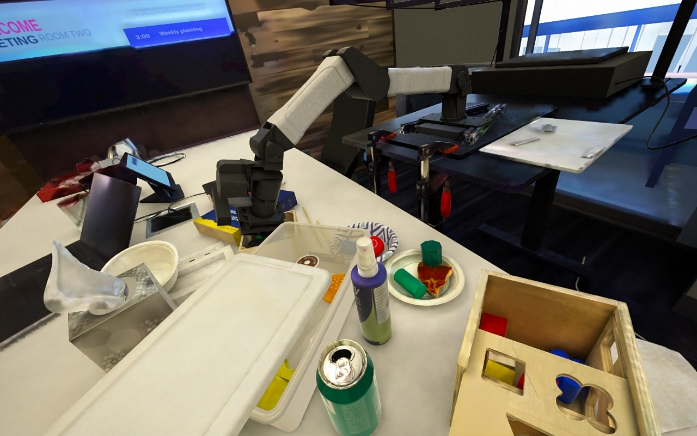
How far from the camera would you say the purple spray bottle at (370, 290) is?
Close to 0.364 metres.
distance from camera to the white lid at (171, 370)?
Roughly 0.318 metres from the viewpoint.
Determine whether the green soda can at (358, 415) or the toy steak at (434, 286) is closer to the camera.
The green soda can is nearer.
